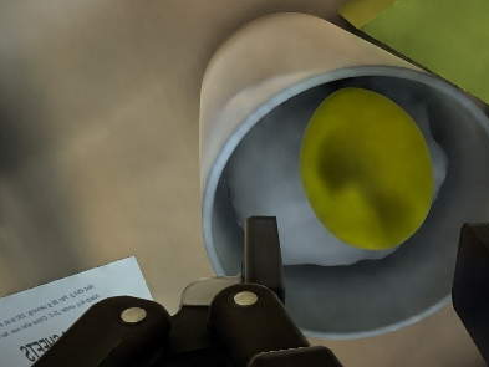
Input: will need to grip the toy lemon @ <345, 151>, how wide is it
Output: approx. 3.7 cm
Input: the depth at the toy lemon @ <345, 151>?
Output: approx. 19.0 cm
